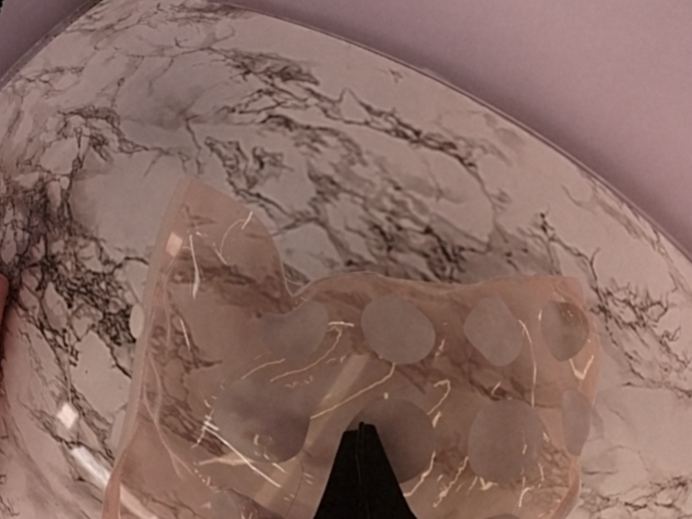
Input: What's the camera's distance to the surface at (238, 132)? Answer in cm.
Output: About 24.7 cm.
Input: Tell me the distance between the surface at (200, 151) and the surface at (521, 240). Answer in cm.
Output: About 24.0 cm.
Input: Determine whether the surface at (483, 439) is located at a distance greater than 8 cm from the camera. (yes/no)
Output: Yes.
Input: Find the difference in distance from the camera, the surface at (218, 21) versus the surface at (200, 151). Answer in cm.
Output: About 6.2 cm.
